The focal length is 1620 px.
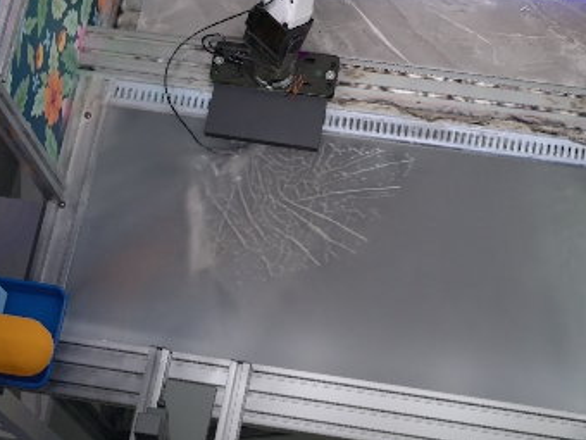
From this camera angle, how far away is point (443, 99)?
2.53 meters

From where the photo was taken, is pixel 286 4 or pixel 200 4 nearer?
pixel 286 4

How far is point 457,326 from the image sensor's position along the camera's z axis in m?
2.41

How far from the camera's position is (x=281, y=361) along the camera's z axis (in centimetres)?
241.6

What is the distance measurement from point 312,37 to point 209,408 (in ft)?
2.06

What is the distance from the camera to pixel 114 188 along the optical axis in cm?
254.0

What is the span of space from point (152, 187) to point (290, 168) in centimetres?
21.7

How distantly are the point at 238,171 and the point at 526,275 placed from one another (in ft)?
1.55

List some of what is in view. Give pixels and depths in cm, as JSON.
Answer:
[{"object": "orange capsule", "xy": [14, 333], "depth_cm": 236.4}]

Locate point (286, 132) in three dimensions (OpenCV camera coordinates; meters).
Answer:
(-0.009, -0.137, 2.520)

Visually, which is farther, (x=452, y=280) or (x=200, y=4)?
(x=200, y=4)

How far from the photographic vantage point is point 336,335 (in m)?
2.42

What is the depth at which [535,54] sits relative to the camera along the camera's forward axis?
2541 mm

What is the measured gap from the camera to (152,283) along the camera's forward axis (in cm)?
247.9

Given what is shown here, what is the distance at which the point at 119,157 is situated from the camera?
2.56 m

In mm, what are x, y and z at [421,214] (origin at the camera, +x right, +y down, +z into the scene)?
(196, -8, 2472)

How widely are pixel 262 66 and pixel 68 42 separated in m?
0.32
